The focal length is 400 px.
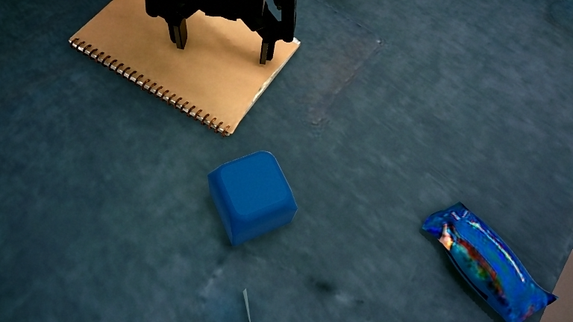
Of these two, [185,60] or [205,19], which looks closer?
[185,60]

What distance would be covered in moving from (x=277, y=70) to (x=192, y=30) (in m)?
0.11

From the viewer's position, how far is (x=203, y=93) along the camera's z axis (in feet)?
1.39

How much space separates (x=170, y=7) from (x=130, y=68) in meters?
0.08

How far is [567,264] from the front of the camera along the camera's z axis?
1.21m

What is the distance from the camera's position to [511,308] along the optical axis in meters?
0.35

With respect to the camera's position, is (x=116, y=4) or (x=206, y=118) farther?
(x=116, y=4)

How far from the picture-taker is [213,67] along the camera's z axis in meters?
0.44

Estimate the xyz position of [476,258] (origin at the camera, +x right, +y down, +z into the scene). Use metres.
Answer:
(0.173, 0.089, 0.361)

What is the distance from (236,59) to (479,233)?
1.018 feet

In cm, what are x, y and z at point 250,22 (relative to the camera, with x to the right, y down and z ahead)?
(-3.5, -13.4, 38.2)

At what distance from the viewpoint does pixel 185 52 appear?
442 millimetres

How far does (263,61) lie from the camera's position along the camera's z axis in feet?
1.44

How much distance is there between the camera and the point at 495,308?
0.36 m

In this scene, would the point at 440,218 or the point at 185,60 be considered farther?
the point at 185,60

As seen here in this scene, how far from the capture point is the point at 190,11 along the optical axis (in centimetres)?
37.7

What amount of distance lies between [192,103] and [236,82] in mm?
54
